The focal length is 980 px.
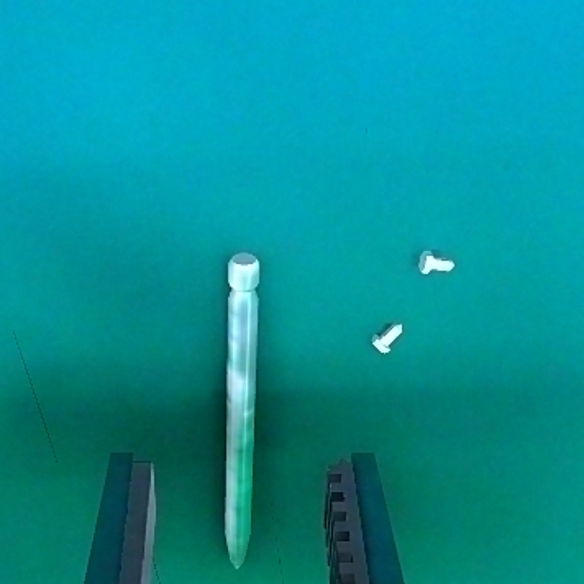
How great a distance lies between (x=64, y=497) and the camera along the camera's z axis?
0.584 ft

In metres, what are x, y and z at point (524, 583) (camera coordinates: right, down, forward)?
(0.047, 0.059, 0.196)

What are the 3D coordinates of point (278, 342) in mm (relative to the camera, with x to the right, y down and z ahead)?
(-2, 8, 162)

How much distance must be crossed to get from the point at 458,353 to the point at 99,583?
7.2 centimetres

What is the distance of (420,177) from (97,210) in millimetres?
48

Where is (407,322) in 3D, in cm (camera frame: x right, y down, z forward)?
(1.9, 0.5, 16.1)

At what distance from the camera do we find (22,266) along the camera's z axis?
152 mm

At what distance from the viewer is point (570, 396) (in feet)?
0.561

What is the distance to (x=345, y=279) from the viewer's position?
0.513ft

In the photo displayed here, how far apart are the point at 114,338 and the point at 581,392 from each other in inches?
3.17

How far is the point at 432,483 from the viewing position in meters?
0.180

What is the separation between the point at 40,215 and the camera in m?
0.148

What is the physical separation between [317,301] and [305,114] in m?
0.031

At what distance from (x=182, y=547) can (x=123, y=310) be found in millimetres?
56

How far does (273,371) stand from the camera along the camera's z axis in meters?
0.165

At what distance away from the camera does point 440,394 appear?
6.67 inches

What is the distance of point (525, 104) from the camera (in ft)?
0.469
